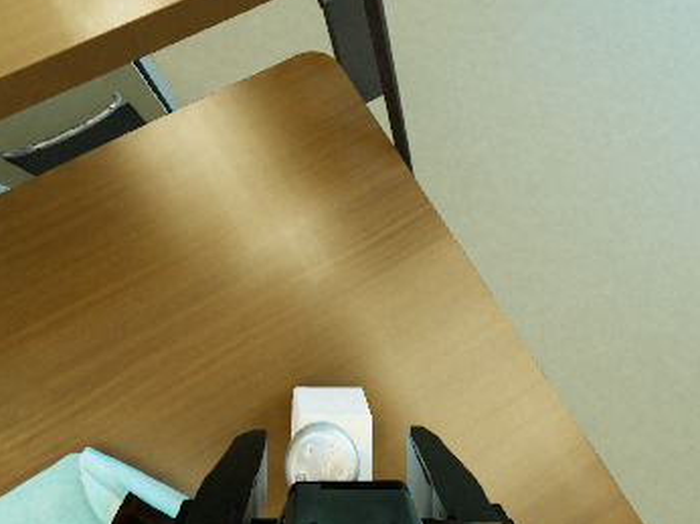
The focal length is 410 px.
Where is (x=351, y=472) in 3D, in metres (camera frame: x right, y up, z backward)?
(-0.001, -0.069, -0.149)

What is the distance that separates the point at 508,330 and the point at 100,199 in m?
0.236

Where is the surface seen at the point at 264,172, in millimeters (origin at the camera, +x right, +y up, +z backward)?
(-52, 53, -230)

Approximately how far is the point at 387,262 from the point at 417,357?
0.168 ft

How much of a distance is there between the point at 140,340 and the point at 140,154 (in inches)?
4.13

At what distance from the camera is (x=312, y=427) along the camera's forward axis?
5.95 inches

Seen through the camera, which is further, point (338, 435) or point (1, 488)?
point (1, 488)

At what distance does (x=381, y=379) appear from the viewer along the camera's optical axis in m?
0.221

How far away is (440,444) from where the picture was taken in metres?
0.156

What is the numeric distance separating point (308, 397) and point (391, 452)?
55 millimetres

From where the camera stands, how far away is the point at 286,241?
0.226 metres

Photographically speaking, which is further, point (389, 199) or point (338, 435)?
point (389, 199)

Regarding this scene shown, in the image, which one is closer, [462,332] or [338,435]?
[338,435]

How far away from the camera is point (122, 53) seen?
0.110 m

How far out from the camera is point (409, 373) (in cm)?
22.3

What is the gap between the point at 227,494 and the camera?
0.126 m

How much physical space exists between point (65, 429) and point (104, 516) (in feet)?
0.147

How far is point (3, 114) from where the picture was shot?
0.350 feet

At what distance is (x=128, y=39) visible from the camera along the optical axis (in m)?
0.106

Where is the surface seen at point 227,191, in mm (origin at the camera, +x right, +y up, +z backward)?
(-72, 42, -227)
